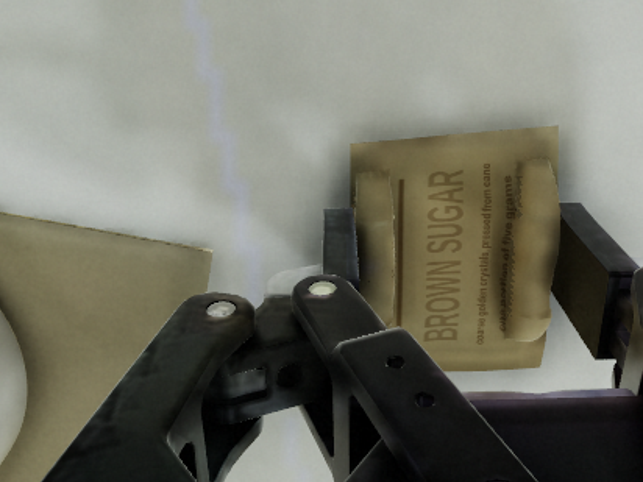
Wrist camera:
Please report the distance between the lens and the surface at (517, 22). 154 millimeters
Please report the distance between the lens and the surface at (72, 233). 170 millimeters
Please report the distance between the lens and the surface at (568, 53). 156 millimeters
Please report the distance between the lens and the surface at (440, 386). 90 millimeters
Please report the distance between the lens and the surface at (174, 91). 160 millimeters
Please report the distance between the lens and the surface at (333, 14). 154 millimeters
